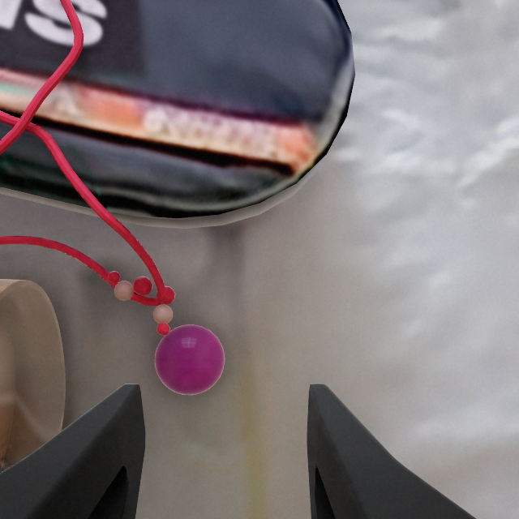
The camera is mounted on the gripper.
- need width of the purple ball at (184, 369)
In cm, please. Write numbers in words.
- two centimetres
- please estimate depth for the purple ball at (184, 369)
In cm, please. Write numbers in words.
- fifteen centimetres
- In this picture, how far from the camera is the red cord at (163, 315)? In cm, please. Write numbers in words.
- fourteen centimetres
